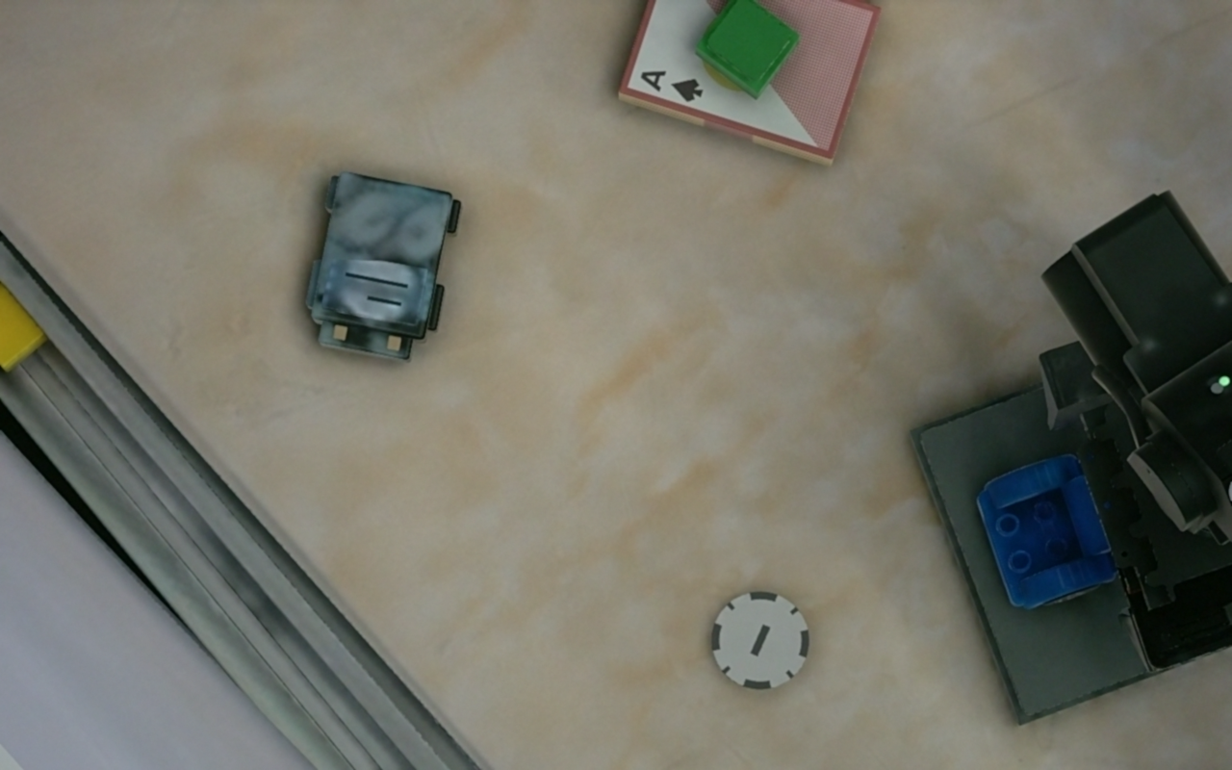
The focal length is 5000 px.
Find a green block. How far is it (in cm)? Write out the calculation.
Position in the image: (731, 51)
Opposite edges: (715, 20), (779, 68)
Apparent size = sqrt((779 - 715)**2 + (68 - 20)**2) = 80 px
Actual size ~ 3.2 cm
Distance = focal length * actual size / apparent size = 5000 * 3.2 / 80 = 200.0 cm
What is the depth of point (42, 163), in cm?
205.0
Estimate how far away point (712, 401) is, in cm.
204.5
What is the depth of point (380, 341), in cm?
203.0
